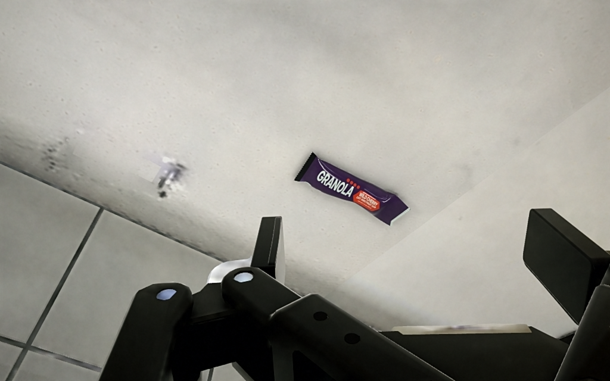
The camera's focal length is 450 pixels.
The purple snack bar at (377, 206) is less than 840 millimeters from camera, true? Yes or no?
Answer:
yes
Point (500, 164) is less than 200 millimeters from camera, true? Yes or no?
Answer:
no
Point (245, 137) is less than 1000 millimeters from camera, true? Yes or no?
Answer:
yes
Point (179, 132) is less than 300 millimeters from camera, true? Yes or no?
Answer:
no
